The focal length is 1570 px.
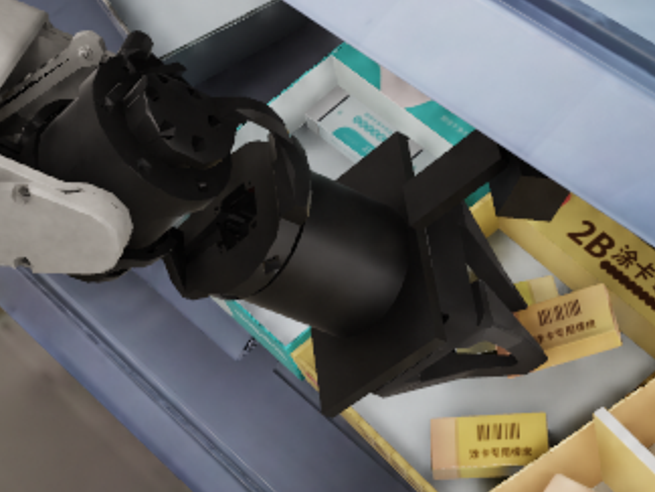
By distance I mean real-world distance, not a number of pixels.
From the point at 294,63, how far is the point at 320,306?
11.06 inches

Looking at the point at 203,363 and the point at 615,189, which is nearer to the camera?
the point at 615,189

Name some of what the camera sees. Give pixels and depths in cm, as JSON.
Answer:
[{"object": "loose yellow eraser", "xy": [581, 333], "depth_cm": 67.8}]

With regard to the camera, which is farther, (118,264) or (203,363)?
(203,363)

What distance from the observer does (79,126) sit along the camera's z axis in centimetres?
53.6

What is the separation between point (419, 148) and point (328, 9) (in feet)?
1.115

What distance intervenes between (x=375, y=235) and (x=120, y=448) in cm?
75.2

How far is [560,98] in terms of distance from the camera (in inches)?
16.35

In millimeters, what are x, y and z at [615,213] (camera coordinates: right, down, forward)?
(74, -8, 406)

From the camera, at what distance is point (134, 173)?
0.529 meters

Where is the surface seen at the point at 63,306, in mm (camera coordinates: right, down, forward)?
(-212, 49, 1253)

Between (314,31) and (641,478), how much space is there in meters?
0.339

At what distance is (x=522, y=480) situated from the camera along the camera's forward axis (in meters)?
0.644

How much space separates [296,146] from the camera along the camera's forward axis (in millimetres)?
583

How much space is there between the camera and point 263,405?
1168 millimetres

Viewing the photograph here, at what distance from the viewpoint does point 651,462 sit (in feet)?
2.059

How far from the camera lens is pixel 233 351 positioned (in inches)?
30.62
